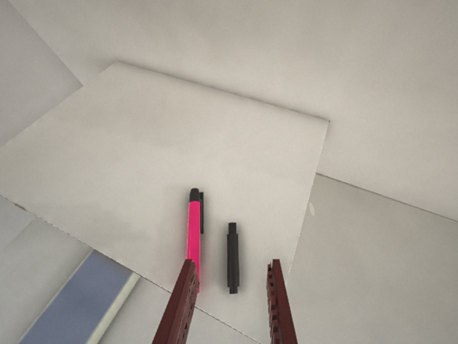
Q1. Is the TCP nearer the surface at x=382, y=131 or the pink pen barrel?
A1. the pink pen barrel

Q2. how much further does the gripper need to advance to be level with the surface at x=200, y=178
A2. about 3.5 in

Q3. Should the jaws be shifted right to match up with the surface at x=200, y=178? (yes/no)
A3. no

Q4. What lateral offset separates the surface at x=99, y=321 from the gripper's fingertips?
A4. left 6.1 in

Q5. In the image seen by the wrist camera, must the arm shift upward or downward to aim at the surface at x=99, y=321?
A5. down

Q6. How far does the arm still need to advance before the fingertips are even with the surface at x=99, y=321?
A6. about 1.6 in

